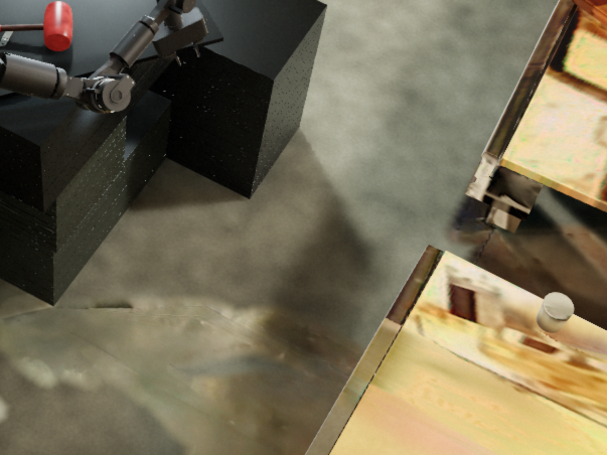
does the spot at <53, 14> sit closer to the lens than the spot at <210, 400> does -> yes
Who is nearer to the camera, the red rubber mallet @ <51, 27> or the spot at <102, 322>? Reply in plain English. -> Comparing the red rubber mallet @ <51, 27> and the spot at <102, 322>, the smaller distance from the camera belongs to the red rubber mallet @ <51, 27>.
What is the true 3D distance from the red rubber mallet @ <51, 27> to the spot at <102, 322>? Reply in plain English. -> A straight line from the red rubber mallet @ <51, 27> to the spot at <102, 322> would be 1.05 m long.
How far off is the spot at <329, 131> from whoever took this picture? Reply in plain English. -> From where the picture was taken, the spot at <329, 131> is about 4.66 m away.
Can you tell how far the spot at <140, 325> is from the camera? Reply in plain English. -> In this image, the depth of the spot at <140, 325> is roughly 4.10 m.
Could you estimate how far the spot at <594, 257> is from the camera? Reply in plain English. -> The photo places the spot at <594, 257> at a depth of 4.52 m.
